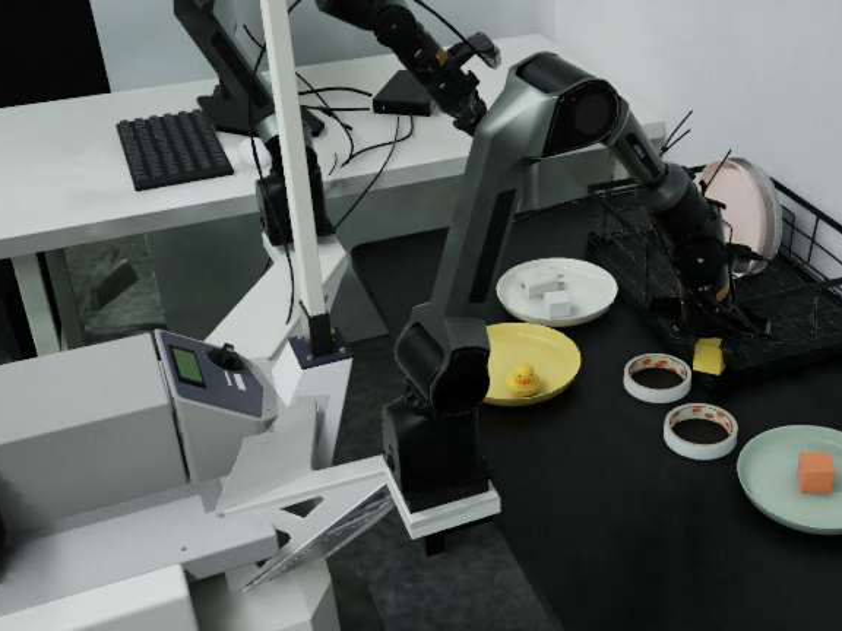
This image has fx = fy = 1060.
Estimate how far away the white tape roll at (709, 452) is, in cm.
131.4
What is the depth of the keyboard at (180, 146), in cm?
175.2
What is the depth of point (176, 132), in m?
1.901
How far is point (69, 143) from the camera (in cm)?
190.7
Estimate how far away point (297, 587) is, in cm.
126.3
